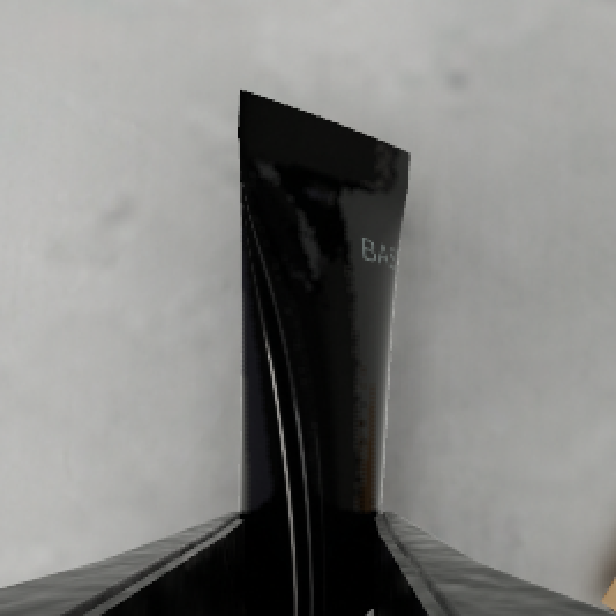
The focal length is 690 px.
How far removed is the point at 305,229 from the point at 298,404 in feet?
0.070

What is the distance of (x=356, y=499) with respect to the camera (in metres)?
0.080

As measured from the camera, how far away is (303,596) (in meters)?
0.076

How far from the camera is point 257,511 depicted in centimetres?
7.9

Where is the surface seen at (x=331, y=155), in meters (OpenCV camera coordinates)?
(0.003, -0.019, 0.091)

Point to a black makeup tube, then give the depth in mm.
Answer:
[298, 234], 85 mm

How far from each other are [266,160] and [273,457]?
0.115ft

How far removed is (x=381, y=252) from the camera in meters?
0.093

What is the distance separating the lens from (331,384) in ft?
0.267

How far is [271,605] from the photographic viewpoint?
0.253ft

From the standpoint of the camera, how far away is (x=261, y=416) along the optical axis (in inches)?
3.15

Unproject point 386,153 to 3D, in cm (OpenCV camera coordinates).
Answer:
(1.1, -2.1, 9.7)

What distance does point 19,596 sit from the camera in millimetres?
41
